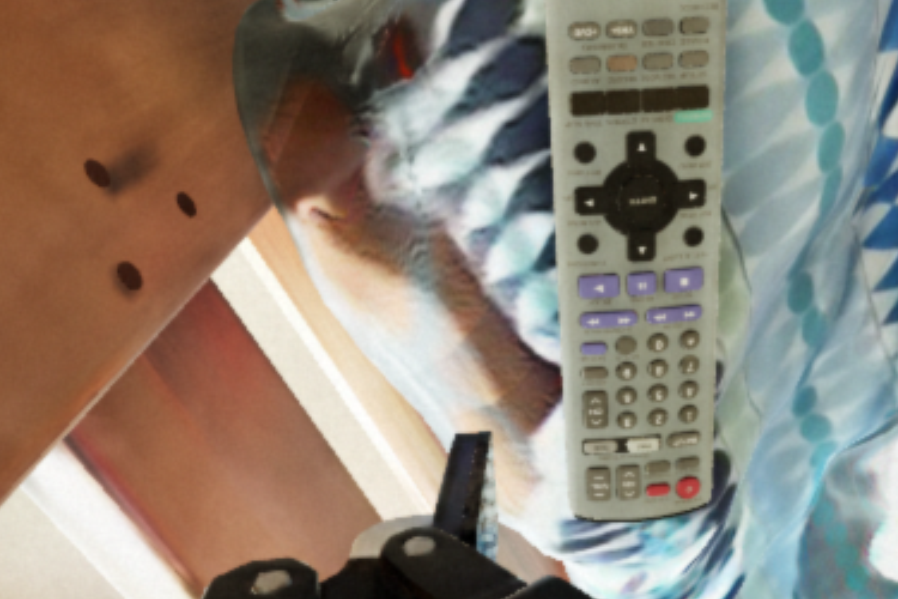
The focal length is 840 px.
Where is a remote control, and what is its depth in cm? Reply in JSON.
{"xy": [638, 401], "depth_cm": 27.4}
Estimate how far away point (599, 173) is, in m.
0.245
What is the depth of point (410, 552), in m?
0.111
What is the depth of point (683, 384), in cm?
27.3
